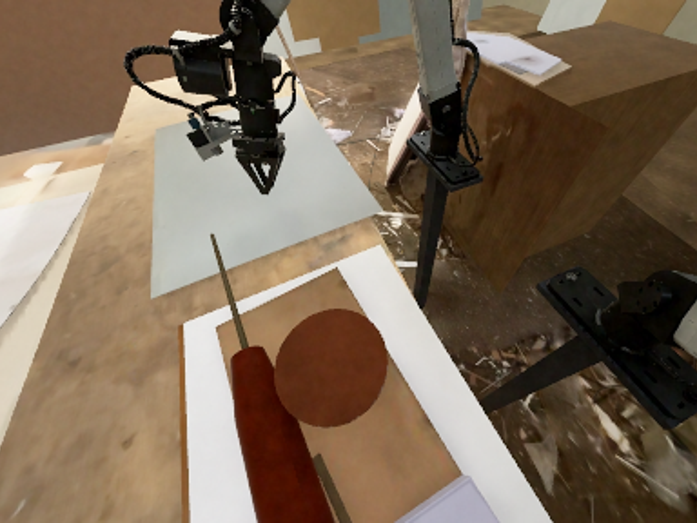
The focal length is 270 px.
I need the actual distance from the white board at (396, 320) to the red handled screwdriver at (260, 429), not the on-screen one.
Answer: 189 mm
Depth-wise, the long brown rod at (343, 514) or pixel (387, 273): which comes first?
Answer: the long brown rod at (343, 514)
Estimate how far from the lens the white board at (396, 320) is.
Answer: 353 mm
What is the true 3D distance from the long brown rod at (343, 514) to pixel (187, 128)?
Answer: 954 mm
